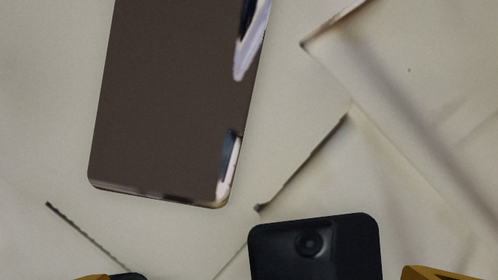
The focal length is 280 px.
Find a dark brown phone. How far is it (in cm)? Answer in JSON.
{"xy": [171, 115], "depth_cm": 13.4}
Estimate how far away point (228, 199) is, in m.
0.14
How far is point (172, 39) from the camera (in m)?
0.13
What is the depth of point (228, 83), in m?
0.13
